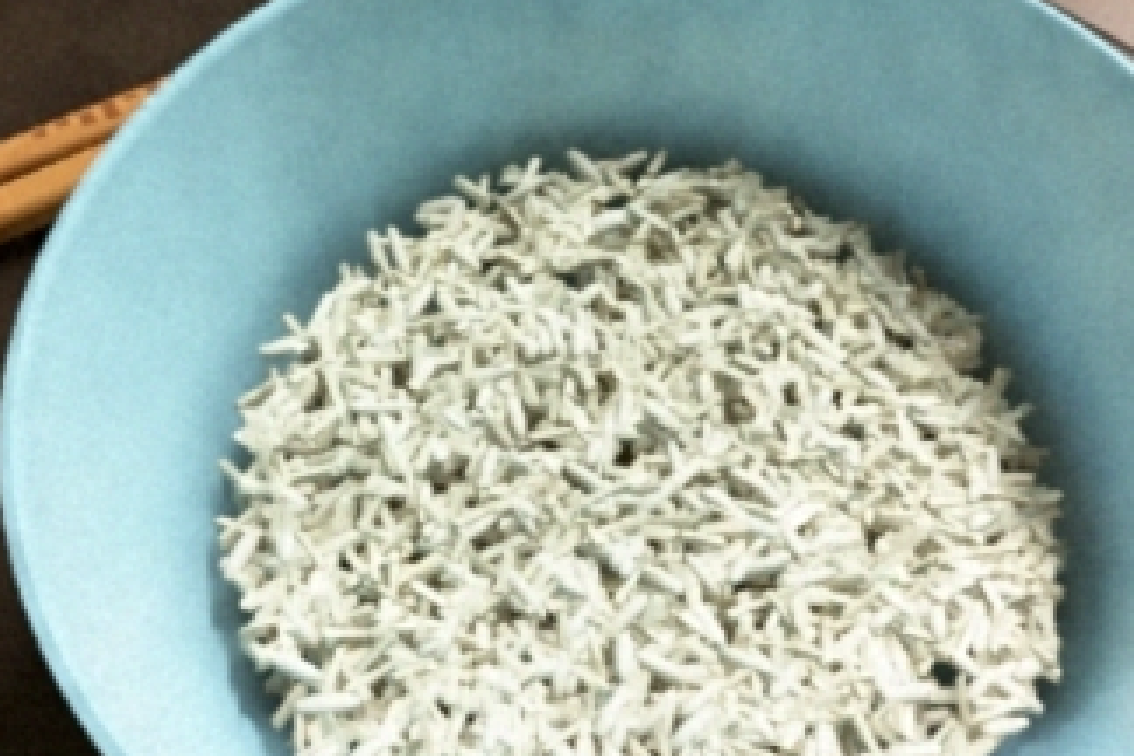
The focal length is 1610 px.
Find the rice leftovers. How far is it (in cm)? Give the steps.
Location: (516, 610)
Edge pixels: (234, 491), (1064, 491)
Size in pixels = 1064 - 234 = 830 px
Physical size ≈ 9.0 cm
Distance = focal length · physical size / size in pixels = 1610 · 9.0 / 830 = 17.5 cm
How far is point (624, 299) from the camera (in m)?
0.19
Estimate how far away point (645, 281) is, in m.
0.19
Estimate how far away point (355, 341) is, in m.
0.18
